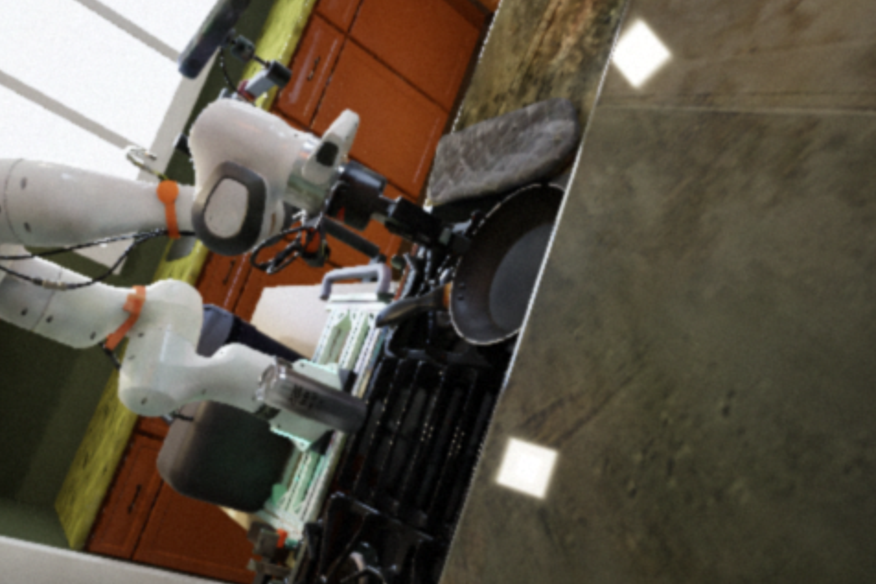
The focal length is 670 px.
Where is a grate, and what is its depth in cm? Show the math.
Location: (444, 397)
Edges: (392, 513), (441, 364)
Apparent size = √((441 - 392)² + (513 - 364)²) = 157 px
Real size ≈ 21.1 cm
Distance = focal length × real size / apparent size = 670 × 21.1 / 157 = 90.0 cm
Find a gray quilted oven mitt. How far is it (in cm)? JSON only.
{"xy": [481, 153], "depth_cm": 106.1}
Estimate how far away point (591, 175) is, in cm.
59.2
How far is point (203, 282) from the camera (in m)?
2.523
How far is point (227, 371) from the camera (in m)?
1.163
